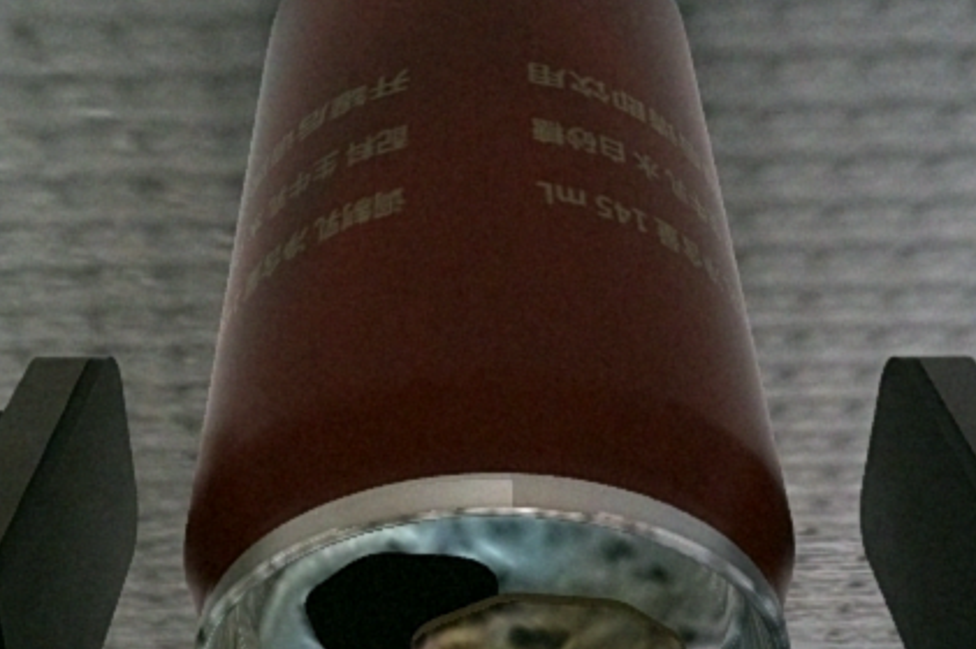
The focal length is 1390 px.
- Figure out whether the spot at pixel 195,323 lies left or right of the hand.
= left
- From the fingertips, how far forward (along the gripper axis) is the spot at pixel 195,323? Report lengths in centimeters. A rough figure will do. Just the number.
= 7
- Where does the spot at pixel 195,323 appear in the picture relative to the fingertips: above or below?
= above
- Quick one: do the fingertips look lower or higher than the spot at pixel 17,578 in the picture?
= higher
